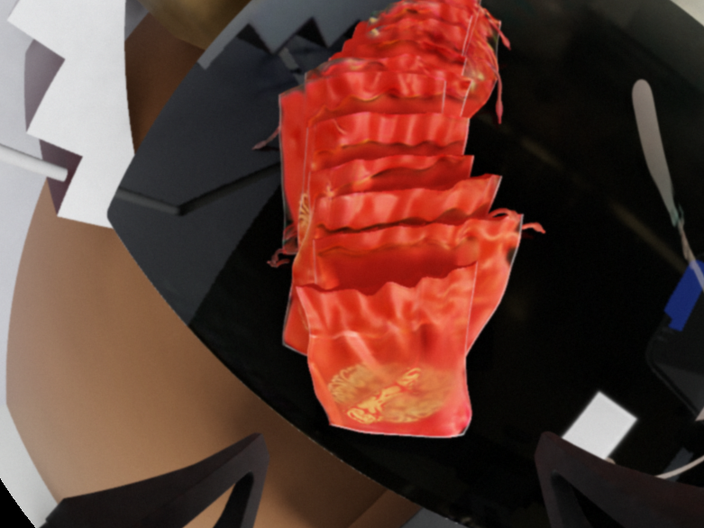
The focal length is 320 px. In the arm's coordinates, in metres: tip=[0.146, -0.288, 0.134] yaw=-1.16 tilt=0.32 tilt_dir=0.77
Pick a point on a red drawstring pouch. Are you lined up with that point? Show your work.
Red drawstring pouch: pixel (416, 350)
Where the gripper would land: (418, 382)
Gap right in the image ≈ 0.000 m
Gap up in the image ≈ 0.022 m
Image right, in the arm's axes = (cos(yaw), sin(yaw)) = (cos(-1.16), sin(-1.16)) = (0.399, -0.917)
Image up, in the arm's axes = (-sin(yaw), cos(yaw)) = (0.917, 0.399)
Move = gap right × image right + gap up × image up = 0.000 × (0.399, -0.917) + 0.022 × (0.917, 0.399) = (0.020, 0.009) m
Goal = tip + move = (0.146, -0.288) + (0.020, 0.009) = (0.166, -0.279) m
Length of the move = √(0.020² + 0.009²) = 0.022 m
Lined up (within 0.02 m)? 0.022 ≥ 0.02, so no
